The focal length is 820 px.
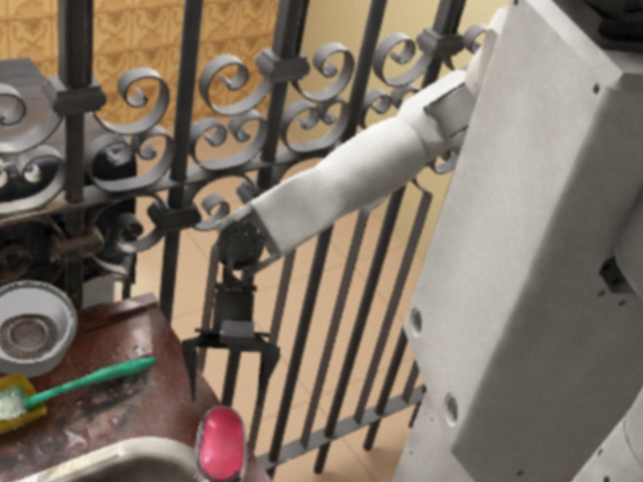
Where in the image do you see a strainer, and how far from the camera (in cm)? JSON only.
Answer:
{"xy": [28, 337], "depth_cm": 114.8}

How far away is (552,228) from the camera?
64.2cm

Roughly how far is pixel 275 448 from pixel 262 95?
3.300ft

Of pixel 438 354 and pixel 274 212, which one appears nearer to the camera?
pixel 438 354

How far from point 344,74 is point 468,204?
0.613m

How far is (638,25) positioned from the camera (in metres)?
0.600

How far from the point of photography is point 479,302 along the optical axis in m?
0.758

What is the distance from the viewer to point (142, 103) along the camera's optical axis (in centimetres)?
113.2

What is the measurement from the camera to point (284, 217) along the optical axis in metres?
1.169

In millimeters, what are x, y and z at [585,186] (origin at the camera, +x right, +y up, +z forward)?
(198, 41, 615)

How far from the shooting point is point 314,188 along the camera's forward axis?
3.884 feet

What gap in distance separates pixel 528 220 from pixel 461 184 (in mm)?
133

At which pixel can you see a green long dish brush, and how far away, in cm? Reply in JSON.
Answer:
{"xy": [18, 406], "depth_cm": 109.3}

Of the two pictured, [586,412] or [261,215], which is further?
[261,215]

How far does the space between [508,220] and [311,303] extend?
0.992 m

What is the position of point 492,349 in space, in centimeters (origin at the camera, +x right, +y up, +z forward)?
(15.2, -9.6, 73.4)

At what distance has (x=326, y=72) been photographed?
4.286 feet

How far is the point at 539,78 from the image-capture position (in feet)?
2.146

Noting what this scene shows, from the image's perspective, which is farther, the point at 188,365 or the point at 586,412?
the point at 188,365
